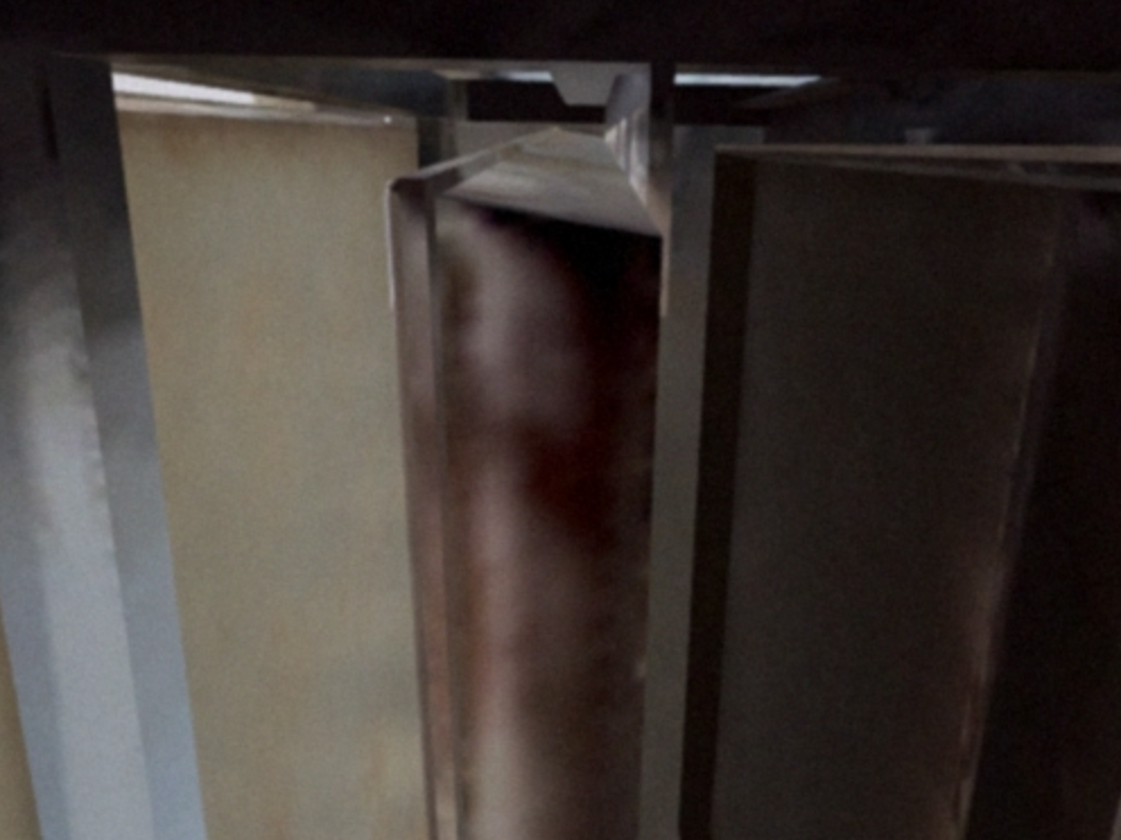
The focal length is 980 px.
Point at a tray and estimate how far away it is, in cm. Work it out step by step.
Pixel: (539, 692)
Endpoints: (414, 622), (648, 607)
Apparent span = sqrt((648 - 414)^2 + (622 - 607)^2) = 234 px
Physical span ≈ 2.4 cm
Distance from the camera = focal length * physical span / apparent span = 980 * 2.4 / 234 = 10.1 cm
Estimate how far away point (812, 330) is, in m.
0.387
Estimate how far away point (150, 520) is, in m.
0.155
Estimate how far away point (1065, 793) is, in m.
0.180
